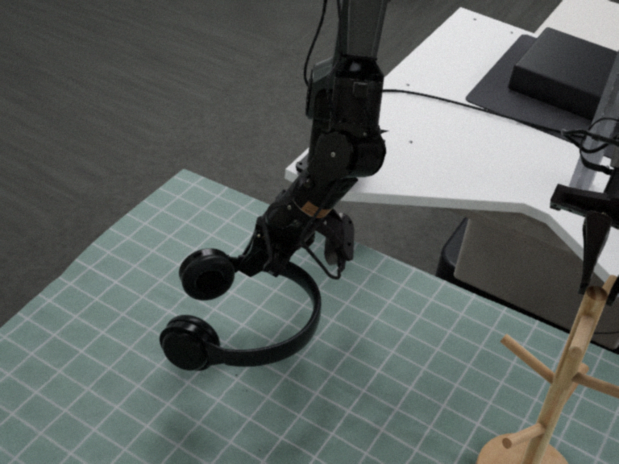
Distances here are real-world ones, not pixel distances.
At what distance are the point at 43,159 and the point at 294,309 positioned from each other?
1.644 meters

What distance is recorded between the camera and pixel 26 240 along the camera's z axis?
7.447 ft

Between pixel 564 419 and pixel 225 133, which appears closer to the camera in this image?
pixel 564 419

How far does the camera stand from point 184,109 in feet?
9.159

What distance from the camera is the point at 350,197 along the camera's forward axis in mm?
1243

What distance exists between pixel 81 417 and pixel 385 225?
153.8 centimetres

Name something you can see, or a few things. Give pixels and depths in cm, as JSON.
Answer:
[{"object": "wooden headphone stand", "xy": [537, 438], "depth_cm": 89.4}, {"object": "black headphones", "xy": [187, 349], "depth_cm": 93.8}]

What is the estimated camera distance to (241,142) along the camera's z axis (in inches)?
105.38

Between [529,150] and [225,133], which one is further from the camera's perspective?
[225,133]

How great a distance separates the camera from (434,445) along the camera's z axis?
99.5 cm

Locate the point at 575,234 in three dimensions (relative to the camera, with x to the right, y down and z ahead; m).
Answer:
(0.394, 0.003, 1.213)

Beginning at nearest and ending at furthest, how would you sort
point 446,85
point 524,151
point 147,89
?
point 524,151 < point 446,85 < point 147,89

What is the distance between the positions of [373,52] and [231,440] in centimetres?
48.4

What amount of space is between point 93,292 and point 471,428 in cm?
54.2

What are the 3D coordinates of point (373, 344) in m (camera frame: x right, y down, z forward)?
(0.086, 0.152, 1.107)

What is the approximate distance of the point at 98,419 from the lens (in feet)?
3.249

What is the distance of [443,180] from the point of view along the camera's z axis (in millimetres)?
1277

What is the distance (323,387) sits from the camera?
104.7 cm
